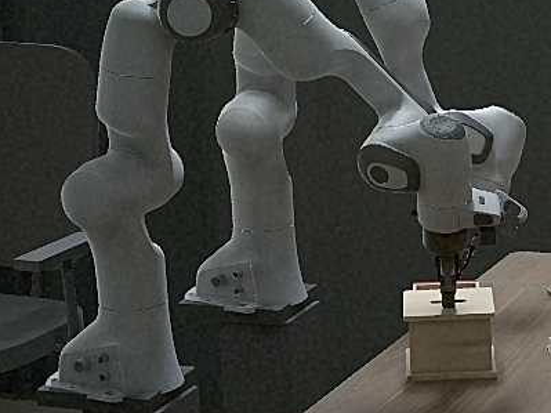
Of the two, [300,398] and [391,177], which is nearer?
[391,177]

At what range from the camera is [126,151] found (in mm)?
3567

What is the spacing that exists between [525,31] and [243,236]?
64.75 inches

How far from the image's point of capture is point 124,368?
3.579 meters

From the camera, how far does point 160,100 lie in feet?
11.489

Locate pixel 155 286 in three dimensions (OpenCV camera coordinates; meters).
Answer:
(-0.191, 0.128, 3.582)

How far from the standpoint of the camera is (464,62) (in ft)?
18.138

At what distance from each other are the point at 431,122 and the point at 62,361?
72.3cm

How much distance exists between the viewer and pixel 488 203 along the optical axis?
3.533m

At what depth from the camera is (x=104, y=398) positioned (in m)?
3.586

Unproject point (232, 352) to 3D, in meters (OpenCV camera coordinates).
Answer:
(-0.078, 0.266, 4.078)

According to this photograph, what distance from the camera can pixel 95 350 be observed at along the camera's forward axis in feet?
11.830

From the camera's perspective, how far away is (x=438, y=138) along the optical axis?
343.7cm

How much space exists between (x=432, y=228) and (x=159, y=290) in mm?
449

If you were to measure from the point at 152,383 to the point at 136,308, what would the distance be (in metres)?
0.125

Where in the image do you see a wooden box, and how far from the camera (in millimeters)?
[470,340], 3634 millimeters
